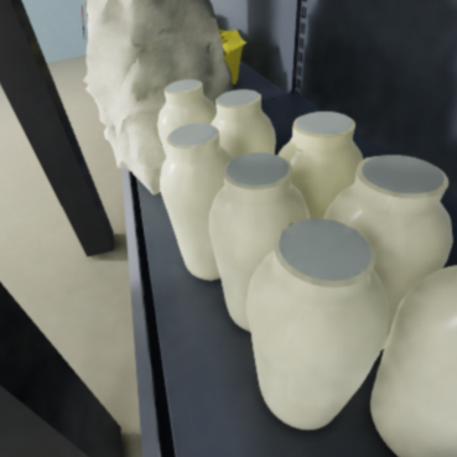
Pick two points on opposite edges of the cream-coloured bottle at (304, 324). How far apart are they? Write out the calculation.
True size ≈ 6.3 cm
Endpoints: (251, 334), (388, 310)
Size in pixels = √((388 - 251)² + (334 - 310)²) = 139 px
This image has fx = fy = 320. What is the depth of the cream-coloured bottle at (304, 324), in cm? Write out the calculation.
Depth = focal length × true size / size in pixels = 320 × 6.3 / 139 = 14.5 cm
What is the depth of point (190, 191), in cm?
24.0
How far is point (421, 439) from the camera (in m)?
0.159
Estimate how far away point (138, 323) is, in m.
0.307
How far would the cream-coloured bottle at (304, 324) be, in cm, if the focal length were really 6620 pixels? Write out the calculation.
Depth = focal length × true size / size in pixels = 6620 × 6.3 / 139 = 300.0 cm
